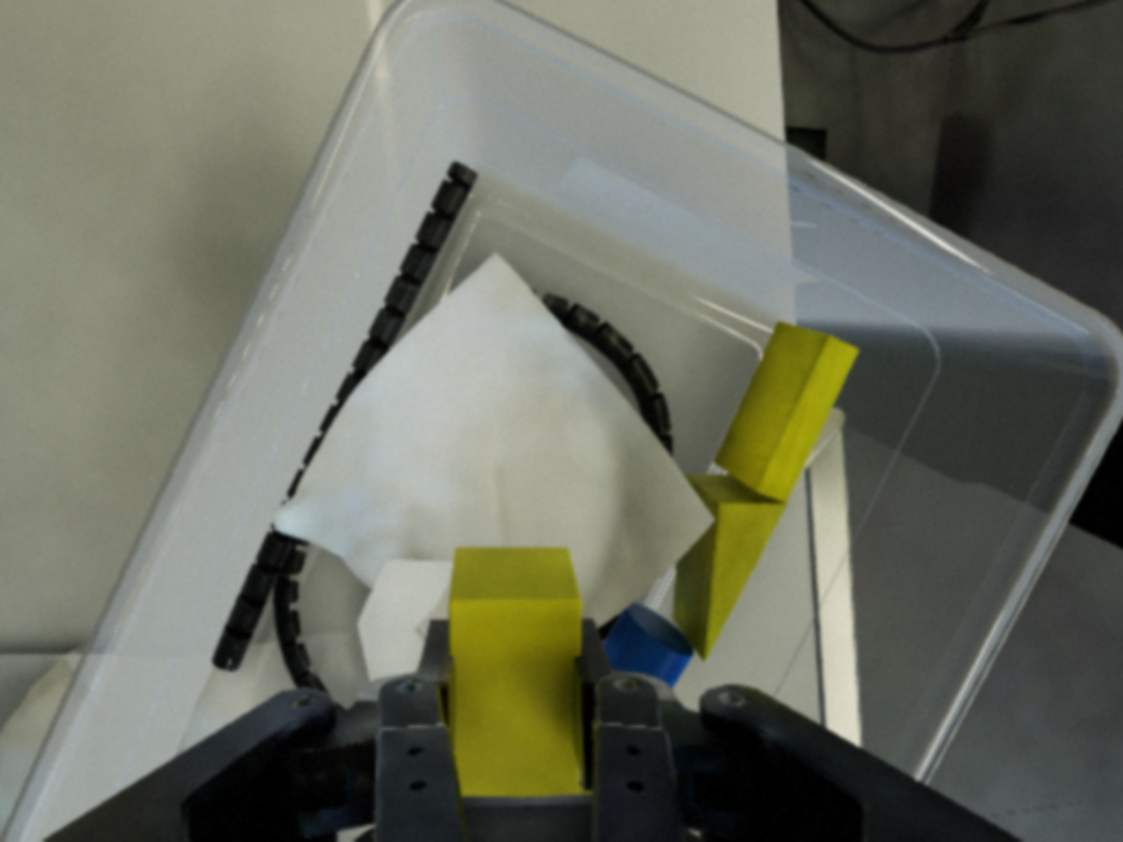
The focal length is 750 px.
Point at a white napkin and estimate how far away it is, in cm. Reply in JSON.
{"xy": [512, 471], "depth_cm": 28.0}
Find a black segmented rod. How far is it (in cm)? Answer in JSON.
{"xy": [433, 236], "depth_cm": 26.4}
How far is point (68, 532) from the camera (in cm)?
28.9
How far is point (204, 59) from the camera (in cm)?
27.3
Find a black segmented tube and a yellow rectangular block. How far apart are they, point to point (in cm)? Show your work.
Black segmented tube: pixel (588, 322), depth ~ 26.9 cm
Yellow rectangular block: pixel (797, 417), depth ~ 25.7 cm
Gap in the image plane ~ 7.8 cm
Depth gap = 26.9 - 25.7 = 1.2 cm
Total distance = sqrt(gap in the image plane**2 + depth gap**2) = sqrt(7.8**2 + 1.2**2) = 7.9 cm
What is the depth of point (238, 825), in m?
0.12
